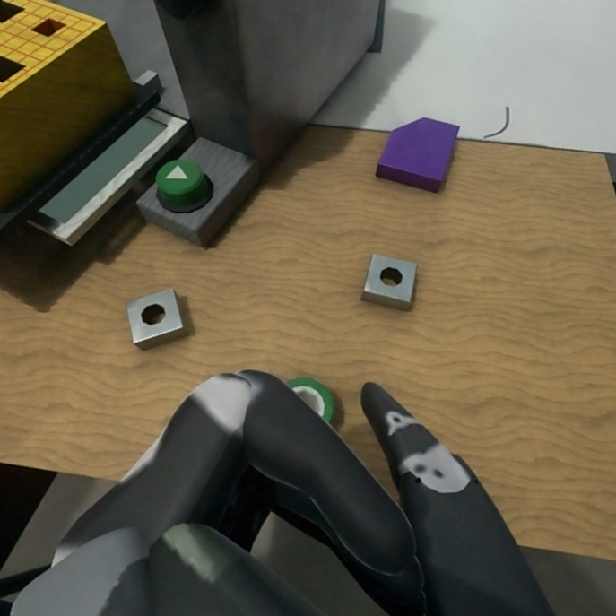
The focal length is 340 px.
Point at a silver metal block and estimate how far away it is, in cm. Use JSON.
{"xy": [383, 293], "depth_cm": 19.5}
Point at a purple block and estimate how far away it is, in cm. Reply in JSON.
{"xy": [410, 158], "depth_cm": 23.7}
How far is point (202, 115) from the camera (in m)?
0.217
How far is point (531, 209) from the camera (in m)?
0.235
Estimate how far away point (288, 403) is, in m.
0.061
